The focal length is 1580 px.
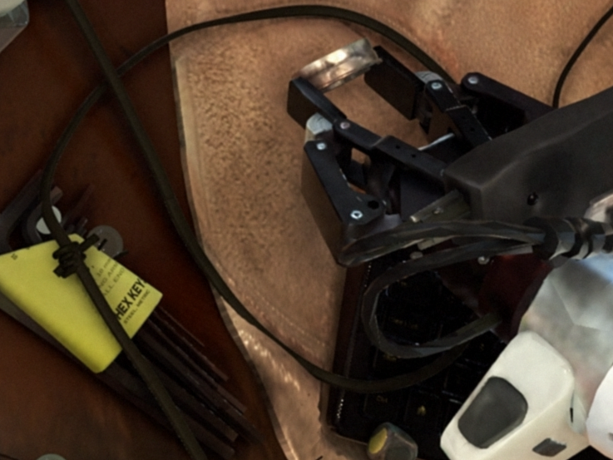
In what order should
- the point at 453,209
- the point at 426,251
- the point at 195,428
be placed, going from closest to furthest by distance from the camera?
the point at 453,209 < the point at 426,251 < the point at 195,428

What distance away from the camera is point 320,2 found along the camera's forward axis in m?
0.831

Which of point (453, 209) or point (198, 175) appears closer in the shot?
point (453, 209)

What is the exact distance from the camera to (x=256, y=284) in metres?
0.783

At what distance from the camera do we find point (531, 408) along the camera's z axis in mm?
642

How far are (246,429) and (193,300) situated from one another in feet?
0.227

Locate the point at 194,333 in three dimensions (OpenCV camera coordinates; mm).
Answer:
(-55, 50, 773)

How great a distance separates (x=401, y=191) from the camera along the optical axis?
707mm

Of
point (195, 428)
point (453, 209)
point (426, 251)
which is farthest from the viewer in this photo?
point (195, 428)

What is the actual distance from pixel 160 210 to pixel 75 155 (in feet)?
0.162

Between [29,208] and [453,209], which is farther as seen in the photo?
[29,208]

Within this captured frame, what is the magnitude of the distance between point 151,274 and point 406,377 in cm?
13.6

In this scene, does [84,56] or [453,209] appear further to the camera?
[84,56]

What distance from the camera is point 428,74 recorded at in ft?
2.536

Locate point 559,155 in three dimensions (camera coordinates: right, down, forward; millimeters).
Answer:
(96, -28, 597)

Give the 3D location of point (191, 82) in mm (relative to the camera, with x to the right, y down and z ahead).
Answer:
(-57, -73, 789)

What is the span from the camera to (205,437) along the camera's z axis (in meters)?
0.747

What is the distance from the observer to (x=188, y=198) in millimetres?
779

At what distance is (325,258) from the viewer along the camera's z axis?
0.802 metres

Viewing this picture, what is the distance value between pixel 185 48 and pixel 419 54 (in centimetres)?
12.4

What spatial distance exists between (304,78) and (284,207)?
0.074 m

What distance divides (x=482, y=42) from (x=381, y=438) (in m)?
0.234

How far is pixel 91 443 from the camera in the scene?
74.0 cm
